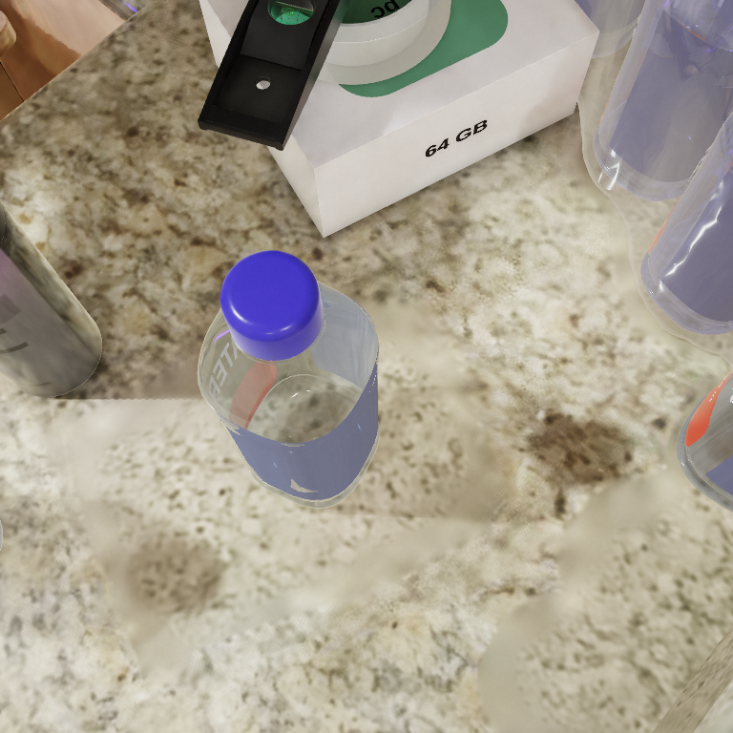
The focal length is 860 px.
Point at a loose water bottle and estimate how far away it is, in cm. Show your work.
Location: (299, 441)
Endpoints: (222, 422), (377, 378)
Size in the image = √((377 - 222)² + (422 - 378)²) = 161 px
Real size ≈ 5.8 cm
Distance from the camera = focal length × real size / size in the image = 860 × 5.8 / 161 = 31.0 cm
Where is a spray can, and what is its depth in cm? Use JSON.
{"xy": [35, 304], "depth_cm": 36.9}
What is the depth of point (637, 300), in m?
0.455
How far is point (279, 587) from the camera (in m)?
0.407
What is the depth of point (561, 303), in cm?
45.5
